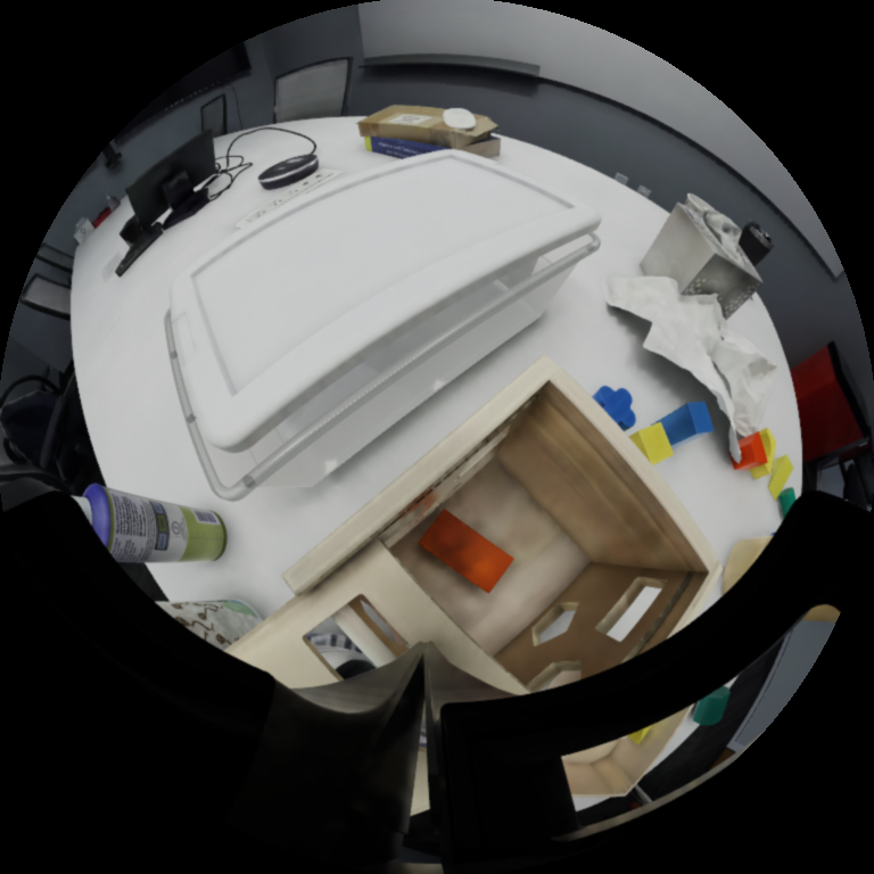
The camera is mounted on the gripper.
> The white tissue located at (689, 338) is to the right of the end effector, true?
Yes.
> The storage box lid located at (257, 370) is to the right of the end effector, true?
No.
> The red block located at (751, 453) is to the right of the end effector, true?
Yes.
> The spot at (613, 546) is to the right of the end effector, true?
Yes.
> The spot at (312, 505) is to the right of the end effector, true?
No.
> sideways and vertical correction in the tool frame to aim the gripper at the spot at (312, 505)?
10.2 cm to the left, 1.3 cm down.
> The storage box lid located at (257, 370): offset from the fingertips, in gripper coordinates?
8.7 cm to the left, 10.0 cm up, 6.5 cm forward.
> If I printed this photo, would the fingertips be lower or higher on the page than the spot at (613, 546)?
Lower.
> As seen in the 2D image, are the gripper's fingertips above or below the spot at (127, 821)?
Above.
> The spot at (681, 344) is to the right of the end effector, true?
Yes.
